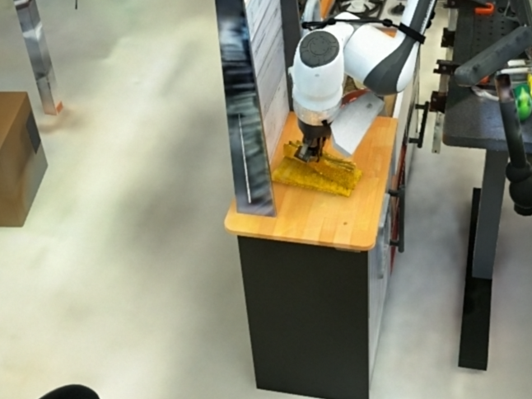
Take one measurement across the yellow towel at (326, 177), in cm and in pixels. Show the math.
Physical span ≈ 16.7 cm
Opposite edges: (282, 159), (354, 188)
Span in the image = sqrt((354 - 282)^2 + (188 - 159)^2) = 78 px
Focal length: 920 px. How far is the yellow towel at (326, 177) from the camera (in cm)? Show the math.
Depth = focal length * physical span / span in the image = 920 * 16.7 / 78 = 197.0 cm
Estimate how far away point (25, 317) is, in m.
2.384
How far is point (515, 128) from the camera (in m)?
1.530
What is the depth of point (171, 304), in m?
2.392
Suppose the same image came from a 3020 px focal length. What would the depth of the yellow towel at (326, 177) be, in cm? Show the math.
Depth = focal length * physical span / span in the image = 3020 * 16.7 / 78 = 646.6 cm
